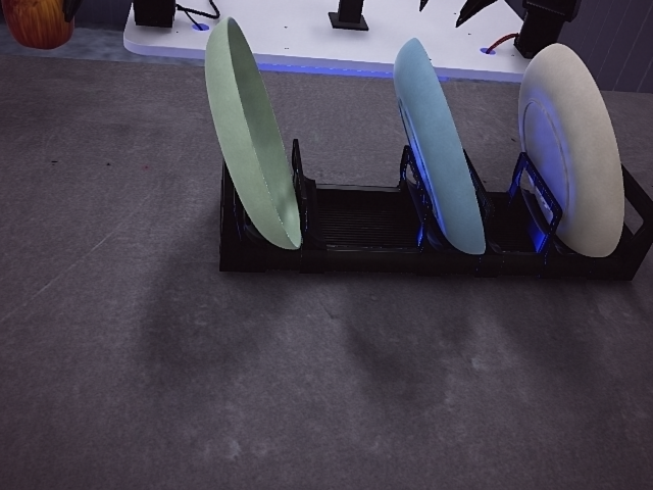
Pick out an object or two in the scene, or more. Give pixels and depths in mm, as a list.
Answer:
- off-white plate (578,162): 520 mm
- green plate (251,175): 461 mm
- blue plate (417,107): 498 mm

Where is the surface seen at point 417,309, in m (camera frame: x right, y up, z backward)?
(0.080, -0.056, -0.564)

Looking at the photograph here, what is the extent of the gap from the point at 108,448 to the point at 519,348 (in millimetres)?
331

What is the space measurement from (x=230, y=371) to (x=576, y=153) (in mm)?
322

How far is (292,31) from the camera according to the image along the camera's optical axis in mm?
1005

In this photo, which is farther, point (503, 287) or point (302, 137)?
point (302, 137)

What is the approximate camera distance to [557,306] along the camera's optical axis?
1.942ft

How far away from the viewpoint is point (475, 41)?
1077 mm

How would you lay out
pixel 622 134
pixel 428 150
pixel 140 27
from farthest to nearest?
pixel 140 27
pixel 622 134
pixel 428 150

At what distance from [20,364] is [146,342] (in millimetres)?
88

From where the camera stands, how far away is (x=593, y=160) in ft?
1.67

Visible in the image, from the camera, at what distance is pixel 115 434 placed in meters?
0.43

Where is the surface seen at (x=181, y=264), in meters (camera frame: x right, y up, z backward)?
(-0.127, -0.017, -0.568)

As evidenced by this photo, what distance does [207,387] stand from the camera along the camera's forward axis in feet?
1.55

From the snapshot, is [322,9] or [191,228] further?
[322,9]

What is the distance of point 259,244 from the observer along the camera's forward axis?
55.9 cm

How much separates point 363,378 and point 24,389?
0.24m

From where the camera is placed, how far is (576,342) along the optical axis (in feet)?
1.84
